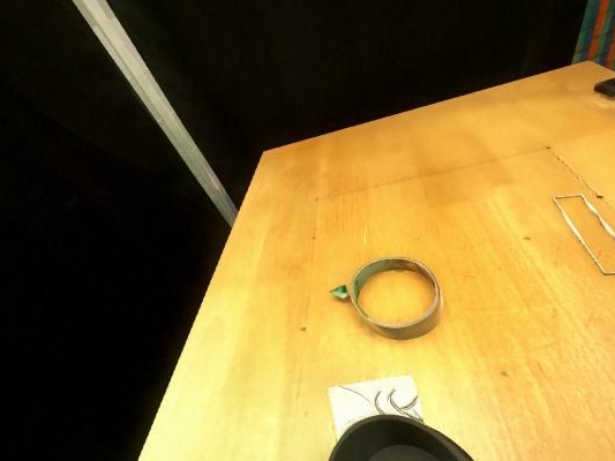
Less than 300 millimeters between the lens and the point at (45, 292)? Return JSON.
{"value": false}
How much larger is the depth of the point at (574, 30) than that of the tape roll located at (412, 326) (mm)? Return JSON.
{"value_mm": 370}
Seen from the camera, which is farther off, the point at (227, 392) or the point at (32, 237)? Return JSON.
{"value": "point at (32, 237)"}
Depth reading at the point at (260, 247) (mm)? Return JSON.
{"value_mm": 419}
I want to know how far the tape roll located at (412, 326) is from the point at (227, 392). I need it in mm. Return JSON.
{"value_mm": 186}
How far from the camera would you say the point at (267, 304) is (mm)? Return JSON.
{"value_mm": 338}
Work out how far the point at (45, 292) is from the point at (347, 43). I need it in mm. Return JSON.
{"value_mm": 697}
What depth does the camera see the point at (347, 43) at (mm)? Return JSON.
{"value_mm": 574}
